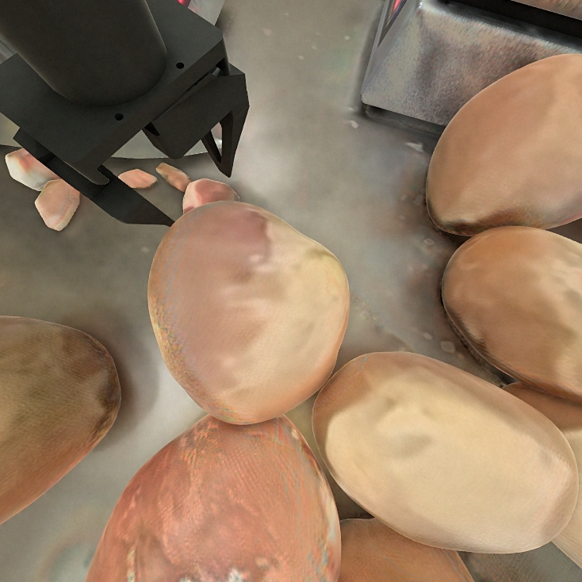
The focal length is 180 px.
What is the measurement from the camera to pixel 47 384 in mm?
123

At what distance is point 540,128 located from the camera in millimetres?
130

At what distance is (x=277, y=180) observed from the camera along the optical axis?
210 millimetres

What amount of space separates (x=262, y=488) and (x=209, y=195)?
9.84 inches

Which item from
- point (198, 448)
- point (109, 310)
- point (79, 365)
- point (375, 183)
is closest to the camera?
point (198, 448)

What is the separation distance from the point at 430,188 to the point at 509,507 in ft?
0.80

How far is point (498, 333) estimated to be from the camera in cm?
14.4

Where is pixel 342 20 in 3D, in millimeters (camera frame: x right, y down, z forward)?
(74, -392, 254)

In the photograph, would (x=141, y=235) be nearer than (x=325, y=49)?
Yes

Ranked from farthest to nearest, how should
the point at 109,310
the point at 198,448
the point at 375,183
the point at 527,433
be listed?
the point at 375,183, the point at 109,310, the point at 198,448, the point at 527,433

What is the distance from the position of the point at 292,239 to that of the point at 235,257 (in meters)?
0.03

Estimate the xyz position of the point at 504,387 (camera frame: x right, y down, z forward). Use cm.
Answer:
(20.0, 9.0, 16.5)

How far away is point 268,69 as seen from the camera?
23.5 centimetres

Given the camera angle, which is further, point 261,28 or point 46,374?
point 261,28

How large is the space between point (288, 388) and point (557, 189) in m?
0.27

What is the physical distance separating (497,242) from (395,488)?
0.19m

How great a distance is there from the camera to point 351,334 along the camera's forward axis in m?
0.19

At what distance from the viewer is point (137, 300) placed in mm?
183

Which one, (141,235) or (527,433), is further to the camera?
(141,235)

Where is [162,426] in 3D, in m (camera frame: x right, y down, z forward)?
(-0.119, 0.126, 0.166)

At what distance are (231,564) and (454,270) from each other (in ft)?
0.83

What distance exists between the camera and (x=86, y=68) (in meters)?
0.07

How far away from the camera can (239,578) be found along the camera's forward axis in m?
0.09
